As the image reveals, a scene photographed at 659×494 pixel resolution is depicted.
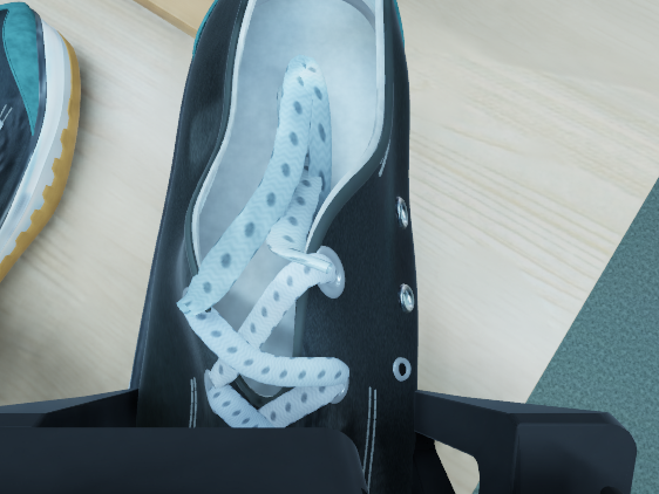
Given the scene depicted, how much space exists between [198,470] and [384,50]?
120 mm

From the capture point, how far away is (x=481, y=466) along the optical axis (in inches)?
5.28

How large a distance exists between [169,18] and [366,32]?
16.0 centimetres

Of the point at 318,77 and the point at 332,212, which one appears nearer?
the point at 332,212

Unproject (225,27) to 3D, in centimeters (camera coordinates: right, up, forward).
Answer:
(-2.8, 5.8, 19.1)

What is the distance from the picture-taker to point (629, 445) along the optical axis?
0.12 meters

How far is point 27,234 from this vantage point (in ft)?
0.97

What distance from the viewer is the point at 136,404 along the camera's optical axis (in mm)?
182

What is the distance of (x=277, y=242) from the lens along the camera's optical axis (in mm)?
146

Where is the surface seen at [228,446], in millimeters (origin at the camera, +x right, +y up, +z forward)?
(-16, -31, 109)

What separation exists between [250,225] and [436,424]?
0.06m

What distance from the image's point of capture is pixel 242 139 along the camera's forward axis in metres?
0.22

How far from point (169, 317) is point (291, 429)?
6.7cm

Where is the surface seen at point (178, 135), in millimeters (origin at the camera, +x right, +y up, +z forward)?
(-45, 33, 209)

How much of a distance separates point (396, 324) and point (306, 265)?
0.152 feet

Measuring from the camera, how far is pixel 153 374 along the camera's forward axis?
0.18m

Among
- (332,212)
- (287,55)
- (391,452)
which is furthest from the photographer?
(287,55)

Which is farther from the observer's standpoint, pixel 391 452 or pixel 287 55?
pixel 287 55

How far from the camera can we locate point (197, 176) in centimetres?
18.3

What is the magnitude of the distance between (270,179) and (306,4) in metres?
0.09

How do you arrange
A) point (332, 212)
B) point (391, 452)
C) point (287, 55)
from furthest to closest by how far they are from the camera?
point (287, 55) > point (391, 452) > point (332, 212)

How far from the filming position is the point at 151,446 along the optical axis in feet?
0.35
